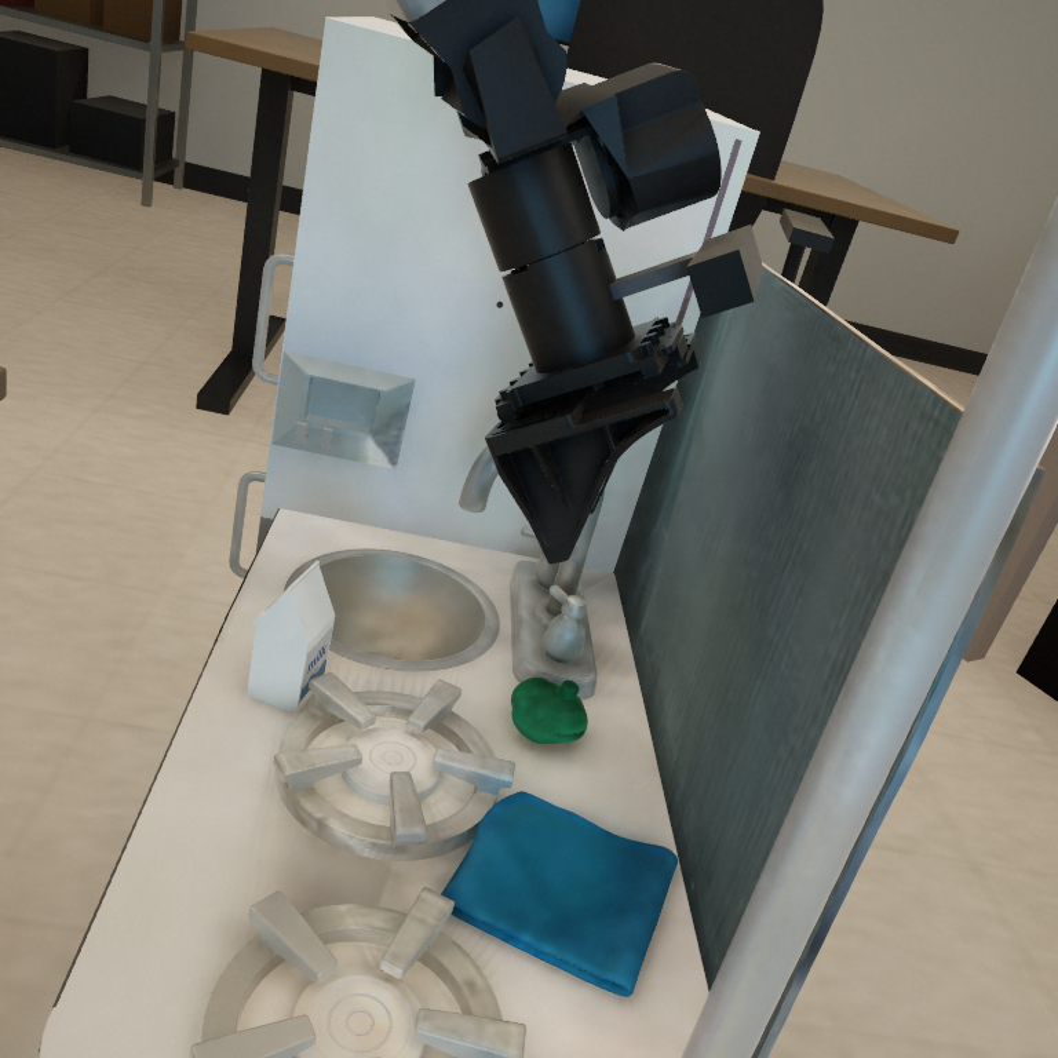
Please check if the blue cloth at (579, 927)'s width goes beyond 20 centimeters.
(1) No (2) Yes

(1) No

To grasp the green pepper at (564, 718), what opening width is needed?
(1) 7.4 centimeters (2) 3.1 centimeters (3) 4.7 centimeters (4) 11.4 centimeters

(3) 4.7 centimeters

